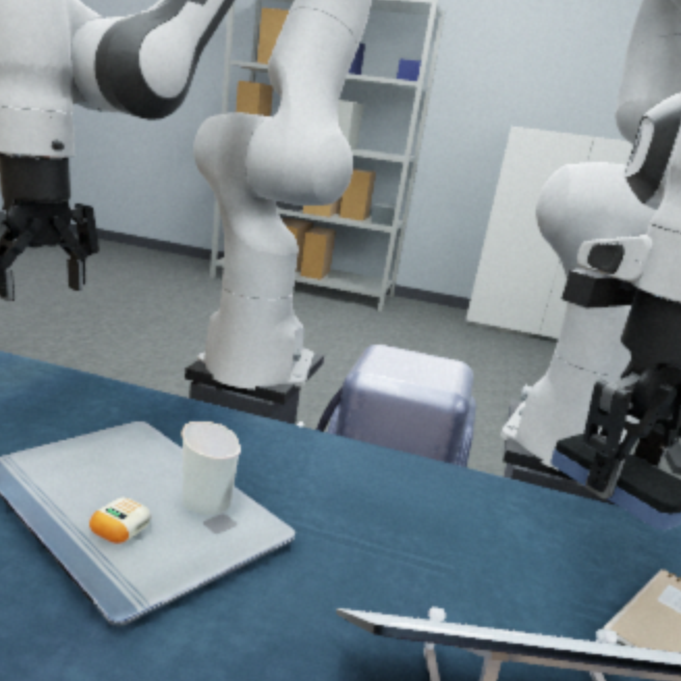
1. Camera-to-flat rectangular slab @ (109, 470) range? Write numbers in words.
Seventy centimetres
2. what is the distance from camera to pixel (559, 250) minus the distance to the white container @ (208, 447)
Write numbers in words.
Fourteen centimetres
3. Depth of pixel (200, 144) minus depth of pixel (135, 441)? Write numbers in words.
Seventeen centimetres
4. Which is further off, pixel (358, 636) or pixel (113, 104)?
Pixel (113, 104)
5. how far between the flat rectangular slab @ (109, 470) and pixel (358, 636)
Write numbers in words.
Thirty-four centimetres
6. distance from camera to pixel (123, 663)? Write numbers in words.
Forty-eight centimetres
